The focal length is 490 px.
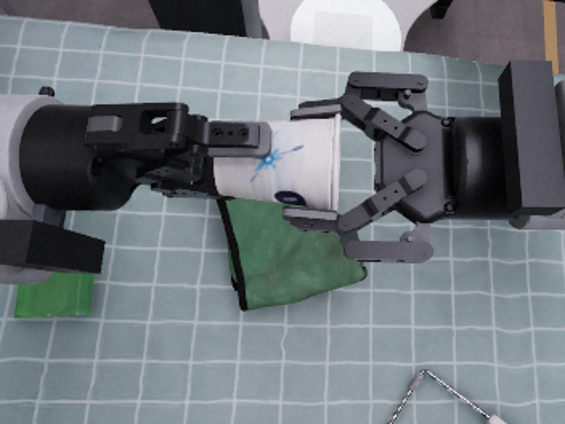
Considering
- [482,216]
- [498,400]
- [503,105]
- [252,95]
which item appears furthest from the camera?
[252,95]

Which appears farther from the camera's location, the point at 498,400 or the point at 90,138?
the point at 498,400

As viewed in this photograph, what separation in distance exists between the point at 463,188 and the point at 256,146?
136 mm

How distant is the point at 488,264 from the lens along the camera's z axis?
0.559 m

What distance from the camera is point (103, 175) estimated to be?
13.50 inches

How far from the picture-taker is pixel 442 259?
1.851 ft

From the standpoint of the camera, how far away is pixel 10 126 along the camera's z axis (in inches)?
13.06

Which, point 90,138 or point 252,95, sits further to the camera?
point 252,95

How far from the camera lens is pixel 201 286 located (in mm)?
565

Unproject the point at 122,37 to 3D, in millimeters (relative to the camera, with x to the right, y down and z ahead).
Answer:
(-195, -219, 624)

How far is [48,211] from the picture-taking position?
1.176ft

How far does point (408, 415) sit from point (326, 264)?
0.189 metres

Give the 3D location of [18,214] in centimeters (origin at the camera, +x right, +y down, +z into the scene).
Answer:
(-16.9, 0.0, 34.8)

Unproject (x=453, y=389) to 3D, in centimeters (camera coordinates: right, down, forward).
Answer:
(18.7, 19.1, 52.2)

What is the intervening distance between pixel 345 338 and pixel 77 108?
0.359m

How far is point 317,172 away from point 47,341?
1.264 ft

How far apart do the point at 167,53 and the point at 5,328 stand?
34.8cm

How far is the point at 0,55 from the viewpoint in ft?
2.036

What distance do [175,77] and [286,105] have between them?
0.139 meters

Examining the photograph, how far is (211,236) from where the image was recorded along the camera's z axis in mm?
576

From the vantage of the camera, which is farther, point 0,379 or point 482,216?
point 0,379

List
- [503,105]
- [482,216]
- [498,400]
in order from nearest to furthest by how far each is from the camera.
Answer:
[503,105] → [482,216] → [498,400]

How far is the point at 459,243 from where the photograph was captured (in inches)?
22.29
